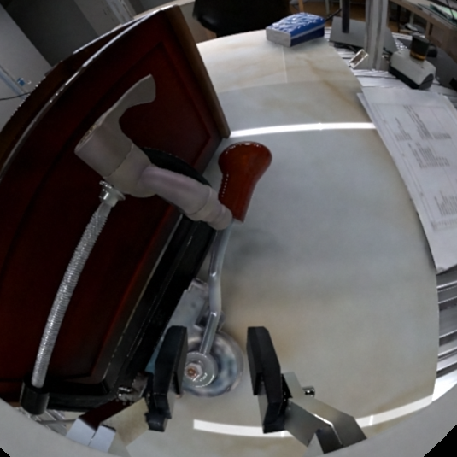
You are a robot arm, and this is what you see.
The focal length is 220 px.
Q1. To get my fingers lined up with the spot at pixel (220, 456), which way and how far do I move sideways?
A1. right by 2 millimetres

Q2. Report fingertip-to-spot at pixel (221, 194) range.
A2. ~112 millimetres

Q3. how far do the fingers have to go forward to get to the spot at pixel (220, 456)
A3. ~22 millimetres

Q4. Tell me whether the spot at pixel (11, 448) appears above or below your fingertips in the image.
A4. below

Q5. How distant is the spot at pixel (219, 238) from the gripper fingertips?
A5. ~82 millimetres

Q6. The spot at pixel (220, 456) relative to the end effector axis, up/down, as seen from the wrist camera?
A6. down by 195 millimetres

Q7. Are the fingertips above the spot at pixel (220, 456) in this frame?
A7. yes

